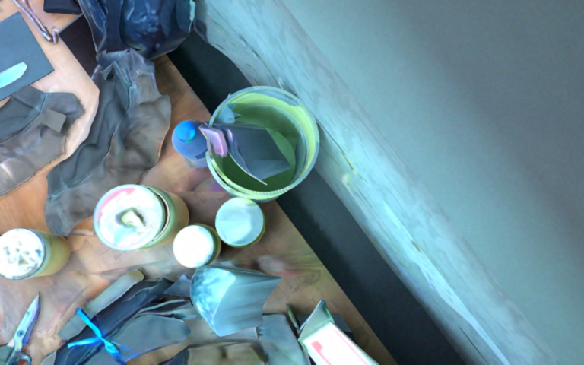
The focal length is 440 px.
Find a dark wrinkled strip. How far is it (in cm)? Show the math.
Location: (107, 164)
Edges: (66, 236), (154, 69)
Size in the image = √((154 - 66)² + (236 - 69)²) = 189 px
Real size ≈ 33.7 cm
Distance from the camera = focal length × real size / size in the image = 440 × 33.7 / 189 = 78.5 cm
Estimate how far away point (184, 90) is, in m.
0.869
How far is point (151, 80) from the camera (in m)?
0.772
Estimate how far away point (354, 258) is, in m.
0.951
